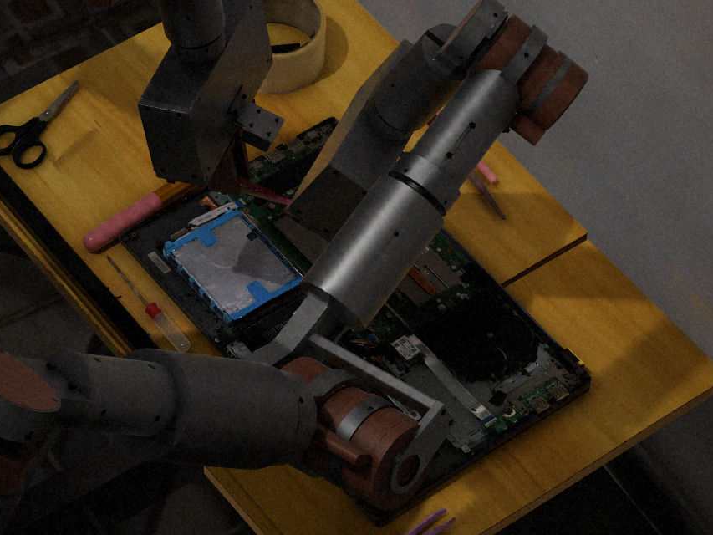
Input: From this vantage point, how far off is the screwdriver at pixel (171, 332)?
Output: ~2.52 m
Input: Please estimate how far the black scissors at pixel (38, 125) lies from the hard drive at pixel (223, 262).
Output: ~0.23 m
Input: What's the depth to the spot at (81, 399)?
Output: ~1.90 m
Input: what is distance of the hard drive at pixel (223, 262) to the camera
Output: ~2.56 m
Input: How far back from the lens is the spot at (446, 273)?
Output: ~2.55 m
